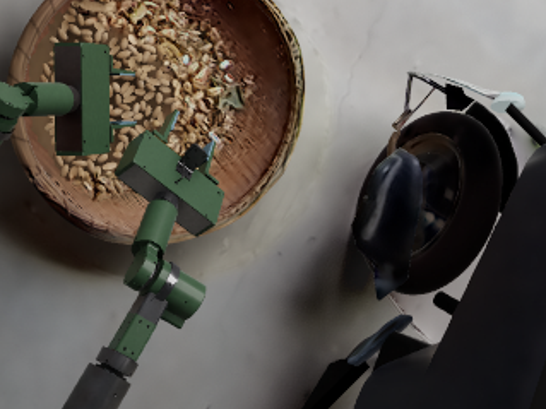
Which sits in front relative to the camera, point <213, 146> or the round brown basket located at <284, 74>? point <213, 146>
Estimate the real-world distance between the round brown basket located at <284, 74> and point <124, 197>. 1.2 feet
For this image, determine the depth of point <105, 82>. 4.2 feet
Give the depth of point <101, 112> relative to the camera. 4.1 feet
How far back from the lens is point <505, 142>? 5.1 feet
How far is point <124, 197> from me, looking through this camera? 5.2 feet
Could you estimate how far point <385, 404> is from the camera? 4.8 feet
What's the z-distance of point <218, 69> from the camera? 5.4 feet
